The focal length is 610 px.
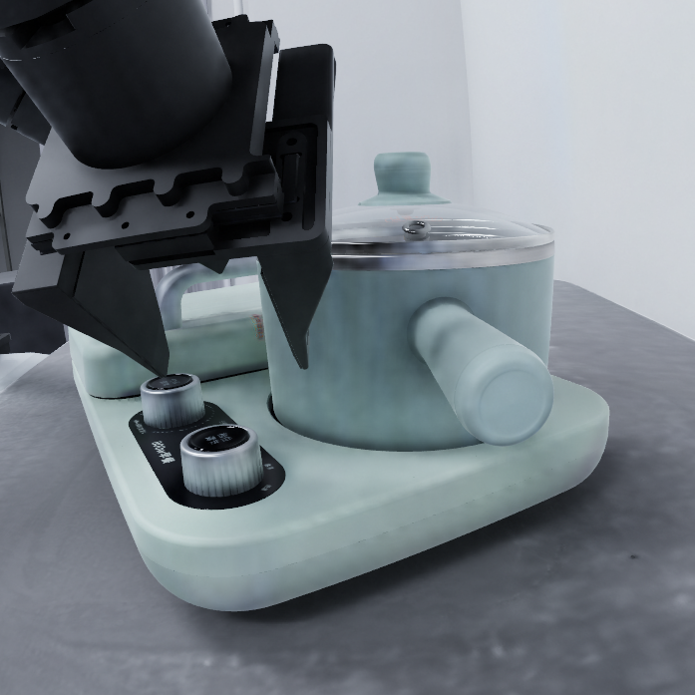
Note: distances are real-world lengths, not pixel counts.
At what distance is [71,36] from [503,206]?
1305mm

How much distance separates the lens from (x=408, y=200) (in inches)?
11.67

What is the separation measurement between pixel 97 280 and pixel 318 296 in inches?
3.15

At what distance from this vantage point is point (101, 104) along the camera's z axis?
0.465ft

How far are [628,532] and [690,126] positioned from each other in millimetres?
532

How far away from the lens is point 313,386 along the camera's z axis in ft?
0.923

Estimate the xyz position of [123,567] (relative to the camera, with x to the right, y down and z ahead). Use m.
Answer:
(-0.111, 0.109, 0.276)

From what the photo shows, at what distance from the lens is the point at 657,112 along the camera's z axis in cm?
66.4

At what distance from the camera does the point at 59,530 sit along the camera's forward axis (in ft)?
1.012

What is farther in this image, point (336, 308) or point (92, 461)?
point (92, 461)

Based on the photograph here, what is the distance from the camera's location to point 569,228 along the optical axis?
0.986 metres

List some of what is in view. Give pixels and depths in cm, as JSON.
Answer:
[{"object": "lid", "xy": [405, 197], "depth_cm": 30.0}]

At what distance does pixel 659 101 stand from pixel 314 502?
0.693 m

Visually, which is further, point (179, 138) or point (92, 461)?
point (92, 461)

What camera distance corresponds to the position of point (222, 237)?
0.170 m

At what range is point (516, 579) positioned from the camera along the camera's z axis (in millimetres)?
259

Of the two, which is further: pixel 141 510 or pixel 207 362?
pixel 207 362

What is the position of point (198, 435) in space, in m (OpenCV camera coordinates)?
(-0.062, 0.036, 0.249)
